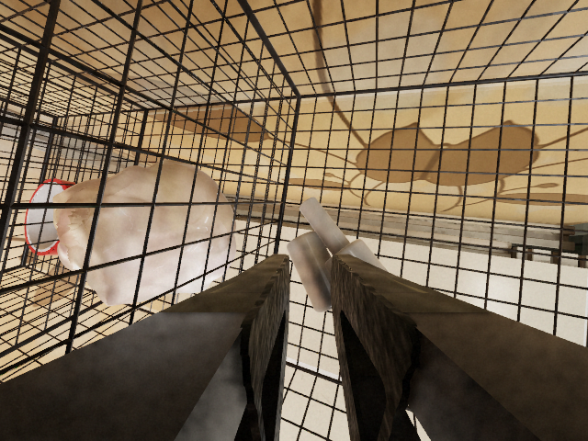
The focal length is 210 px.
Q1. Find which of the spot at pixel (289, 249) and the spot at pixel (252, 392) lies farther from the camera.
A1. the spot at pixel (289, 249)

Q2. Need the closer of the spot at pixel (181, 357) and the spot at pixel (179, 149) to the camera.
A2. the spot at pixel (181, 357)

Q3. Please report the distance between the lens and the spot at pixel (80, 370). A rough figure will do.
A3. about 2 cm

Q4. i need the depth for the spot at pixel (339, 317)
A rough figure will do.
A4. about 6 cm

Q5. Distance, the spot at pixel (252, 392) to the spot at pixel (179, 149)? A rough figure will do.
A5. about 15 cm

